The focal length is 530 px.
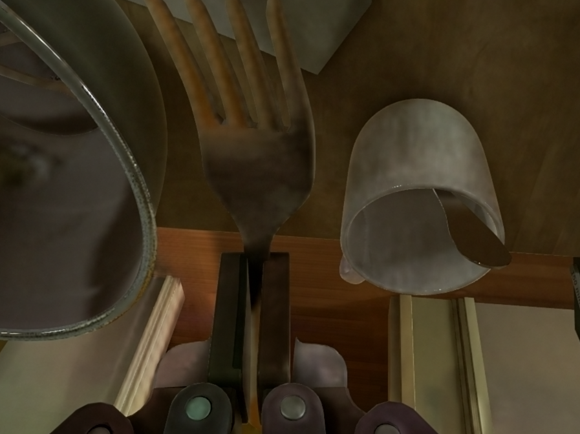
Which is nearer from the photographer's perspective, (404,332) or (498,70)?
(498,70)

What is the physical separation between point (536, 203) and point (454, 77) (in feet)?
0.390

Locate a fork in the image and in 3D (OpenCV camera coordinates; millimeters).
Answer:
[249,179], at (-10, -9, 122)

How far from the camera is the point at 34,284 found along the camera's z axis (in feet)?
1.151

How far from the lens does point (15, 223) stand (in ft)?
1.242

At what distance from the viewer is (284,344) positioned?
115 millimetres

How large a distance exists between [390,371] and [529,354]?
0.447m

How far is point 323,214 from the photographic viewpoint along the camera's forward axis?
0.404m

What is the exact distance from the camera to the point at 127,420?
0.329 feet

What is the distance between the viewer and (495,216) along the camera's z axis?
0.254m

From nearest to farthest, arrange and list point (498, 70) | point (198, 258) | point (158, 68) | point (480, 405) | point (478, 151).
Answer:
point (478, 151), point (498, 70), point (158, 68), point (480, 405), point (198, 258)

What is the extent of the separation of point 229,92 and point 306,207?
0.992ft

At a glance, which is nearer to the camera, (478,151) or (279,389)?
(279,389)

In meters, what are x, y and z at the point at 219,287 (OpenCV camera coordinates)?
(-0.017, 0.017, 0.127)

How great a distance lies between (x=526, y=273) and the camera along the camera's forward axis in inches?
67.32

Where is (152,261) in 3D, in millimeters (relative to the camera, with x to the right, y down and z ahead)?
(-67, 22, 258)

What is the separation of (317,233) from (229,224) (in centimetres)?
7.2

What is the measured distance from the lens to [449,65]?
0.309 metres
